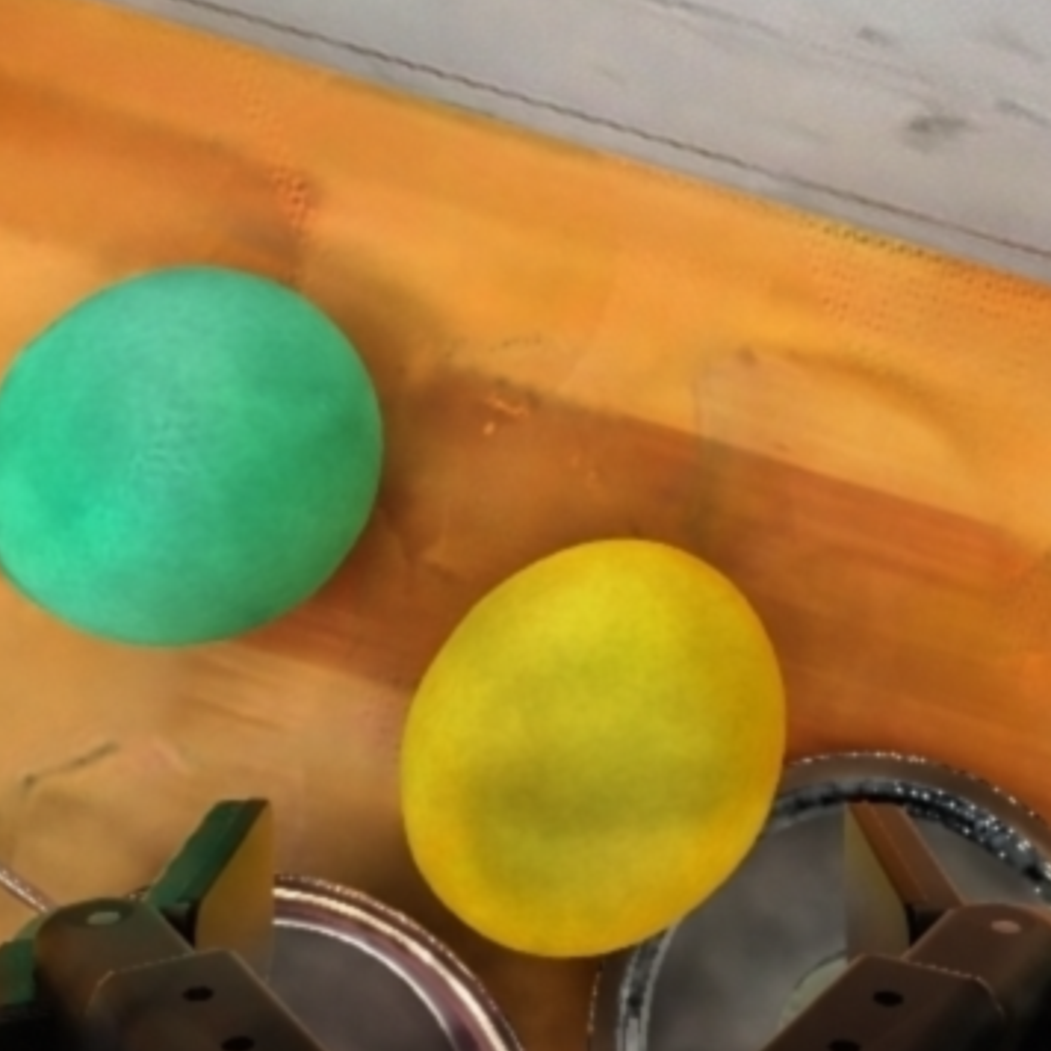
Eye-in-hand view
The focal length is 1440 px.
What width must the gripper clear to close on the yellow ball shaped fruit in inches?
2.5

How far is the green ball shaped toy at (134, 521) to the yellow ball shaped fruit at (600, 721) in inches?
2.9

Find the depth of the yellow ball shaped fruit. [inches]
8.0

